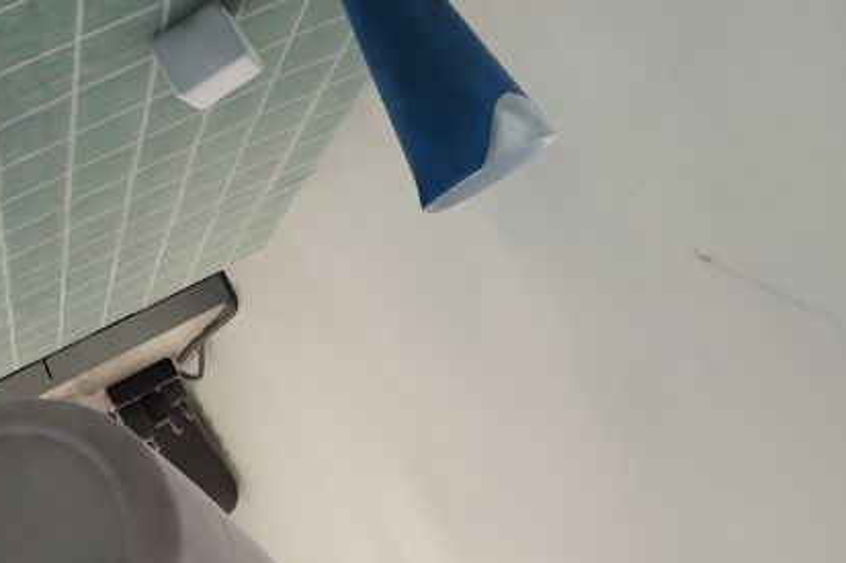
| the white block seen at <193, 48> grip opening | 37 mm |
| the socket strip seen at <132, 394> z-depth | 1288 mm |
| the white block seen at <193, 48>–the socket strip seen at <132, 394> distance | 838 mm |
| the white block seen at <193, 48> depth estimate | 477 mm |
